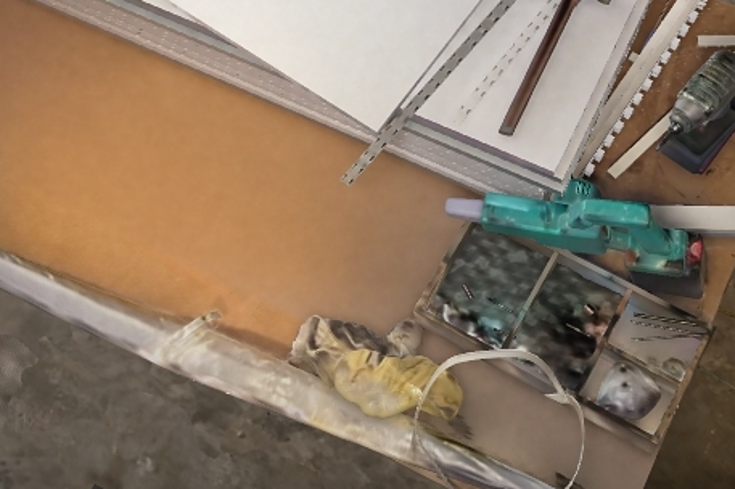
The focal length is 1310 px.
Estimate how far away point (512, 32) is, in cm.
215.4
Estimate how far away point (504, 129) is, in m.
2.062
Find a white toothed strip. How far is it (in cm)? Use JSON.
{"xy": [621, 94], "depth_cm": 229.4}
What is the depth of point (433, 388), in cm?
208.2
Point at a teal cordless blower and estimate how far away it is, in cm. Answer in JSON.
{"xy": [587, 214], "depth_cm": 199.0}
